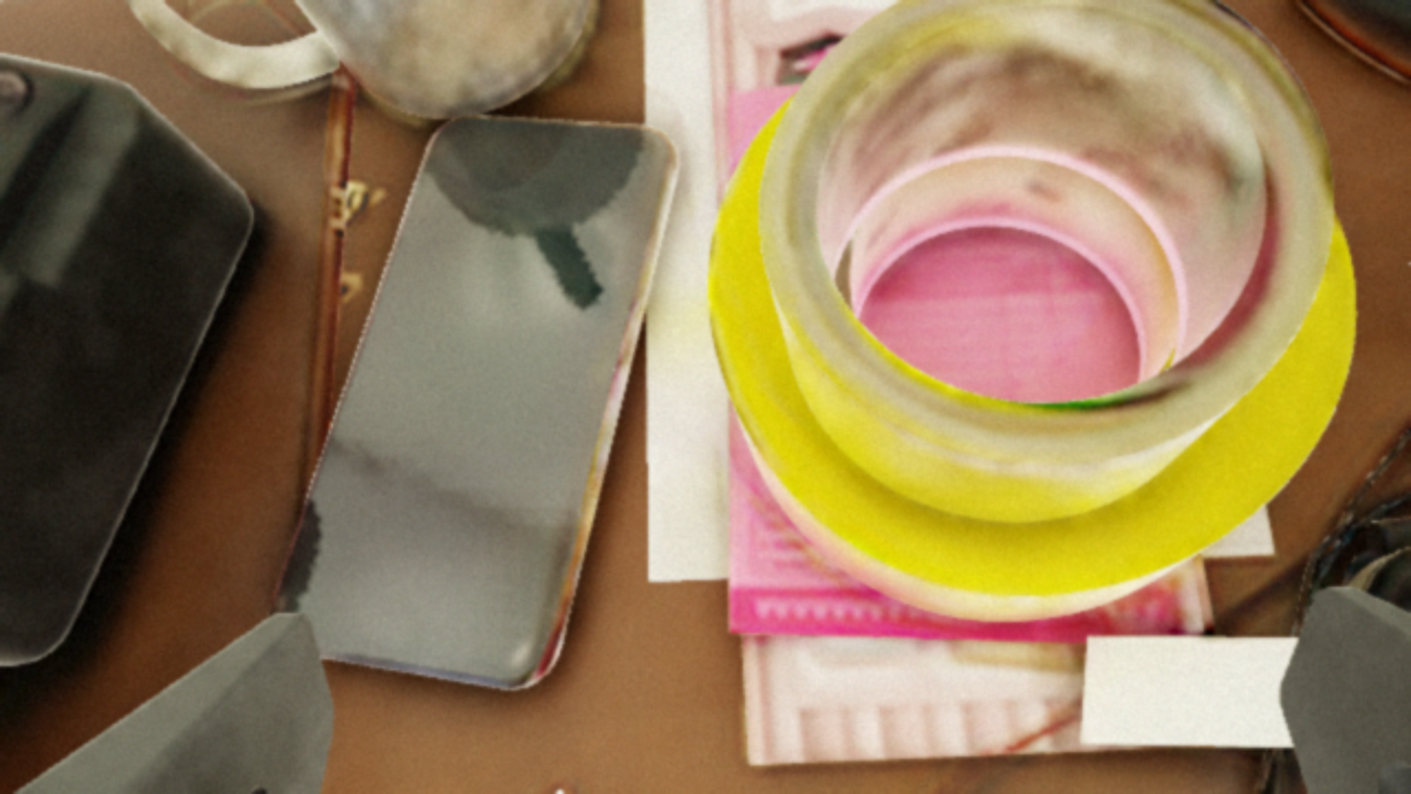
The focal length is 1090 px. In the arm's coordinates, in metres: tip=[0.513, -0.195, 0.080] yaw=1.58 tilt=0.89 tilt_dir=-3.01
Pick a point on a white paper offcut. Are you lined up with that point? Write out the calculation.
White paper offcut: at (1220, 684)
Where the gripper would land if it went straight down: (849, 716)
Offset right in the image ≈ 0.079 m
Offset up in the image ≈ 0.005 m
Image right, in the arm's axes = (cos(yaw), sin(yaw)) = (cos(1.58), sin(1.58)) = (-0.009, 1.000)
Image up, in the arm's axes = (-sin(yaw), cos(yaw)) = (-1.000, -0.009)
Move = offset right · image right + offset up · image up = 0.079 · (-0.009, 1.000) + 0.005 · (-1.000, -0.009) = (-0.006, 0.079) m
Target = tip + move = (0.513, -0.195) + (-0.006, 0.079) = (0.507, -0.116) m
Distance to move = √((-0.006)² + 0.079²) = 0.079 m
Lined up (within 0.02 m)? 0.079 ≥ 0.02, so no
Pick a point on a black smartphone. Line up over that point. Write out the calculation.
Black smartphone: at (417, 455)
Where the gripper would land if it went straight down: (849, 716)
Offset right in the image ≈ -0.109 m
Offset up in the image ≈ 0.067 m
Image right, in the arm's axes = (cos(yaw), sin(yaw)) = (cos(1.58), sin(1.58)) = (-0.009, 1.000)
Image up, in the arm's axes = (-sin(yaw), cos(yaw)) = (-1.000, -0.009)
Move = offset right · image right + offset up · image up = -0.109 · (-0.009, 1.000) + 0.067 · (-1.000, -0.009) = (-0.066, -0.110) m
Target = tip + move = (0.513, -0.195) + (-0.066, -0.110) = (0.447, -0.305) m
Distance to move = √((-0.066)² + (-0.110)²) = 0.128 m
Lined up before the move (within 0.02 m)? 0.128 ≥ 0.02, so no
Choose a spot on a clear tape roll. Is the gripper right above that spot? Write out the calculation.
Clear tape roll: at (1209, 188)
Where the gripper would land if it went straight down: (849, 716)
Offset right in the image ≈ 0.072 m
Offset up in the image ≈ 0.090 m
Image right, in the arm's axes = (cos(yaw), sin(yaw)) = (cos(1.58), sin(1.58)) = (-0.009, 1.000)
Image up, in the arm's axes = (-sin(yaw), cos(yaw)) = (-1.000, -0.009)
Move = offset right · image right + offset up · image up = 0.072 · (-0.009, 1.000) + 0.090 · (-1.000, -0.009) = (-0.091, 0.071) m
Target = tip + move = (0.513, -0.195) + (-0.091, 0.071) = (0.422, -0.124) m
Distance to move = √((-0.091)² + 0.071²) = 0.115 m
Lined up (within 0.02 m)? 0.115 ≥ 0.02, so no
